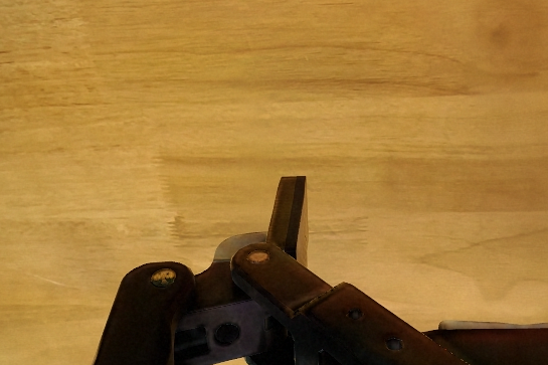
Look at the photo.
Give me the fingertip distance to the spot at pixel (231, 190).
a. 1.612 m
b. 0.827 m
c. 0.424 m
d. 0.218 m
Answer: d
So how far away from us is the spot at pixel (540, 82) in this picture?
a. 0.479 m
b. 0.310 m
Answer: b
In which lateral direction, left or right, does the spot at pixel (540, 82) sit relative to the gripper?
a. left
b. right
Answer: b
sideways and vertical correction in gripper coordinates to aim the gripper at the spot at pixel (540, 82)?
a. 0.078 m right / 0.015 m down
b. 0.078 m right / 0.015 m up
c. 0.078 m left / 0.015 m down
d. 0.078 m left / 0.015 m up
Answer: a
